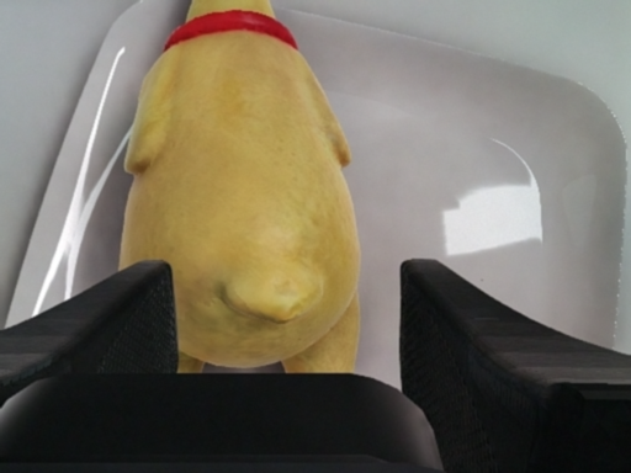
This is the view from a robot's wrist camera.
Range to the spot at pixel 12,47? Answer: 0.29m
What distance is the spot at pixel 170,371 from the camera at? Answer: 0.12m
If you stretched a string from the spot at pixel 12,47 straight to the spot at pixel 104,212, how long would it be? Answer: 0.09m
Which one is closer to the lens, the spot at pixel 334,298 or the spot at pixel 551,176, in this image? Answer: The spot at pixel 334,298
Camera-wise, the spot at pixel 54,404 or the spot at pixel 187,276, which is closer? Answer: The spot at pixel 54,404
